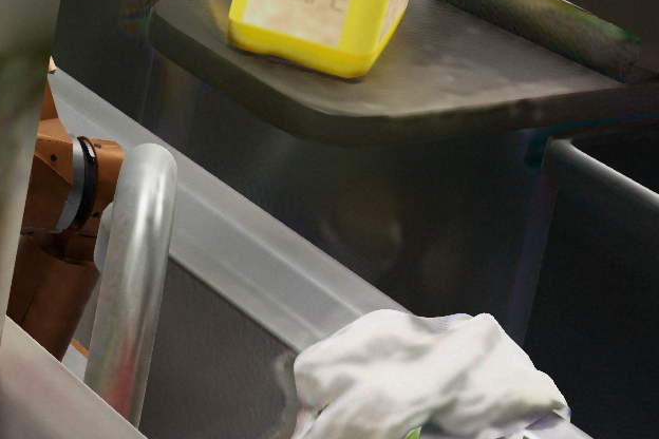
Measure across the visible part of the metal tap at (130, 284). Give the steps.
True size ≈ 1.8 cm
Endpoints: (101, 280), (162, 289)
Size in pixels = sqrt((162 - 101)^2 + (289 - 280)^2) = 62 px
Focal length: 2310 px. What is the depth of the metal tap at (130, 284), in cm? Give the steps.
Depth = focal length * true size / size in pixels = 2310 * 1.8 / 62 = 67.1 cm
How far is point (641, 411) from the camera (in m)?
1.983
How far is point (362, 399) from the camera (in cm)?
118.3
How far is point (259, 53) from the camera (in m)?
1.925
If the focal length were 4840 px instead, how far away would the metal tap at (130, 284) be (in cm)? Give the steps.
Depth = focal length * true size / size in pixels = 4840 * 1.8 / 62 = 140.5 cm
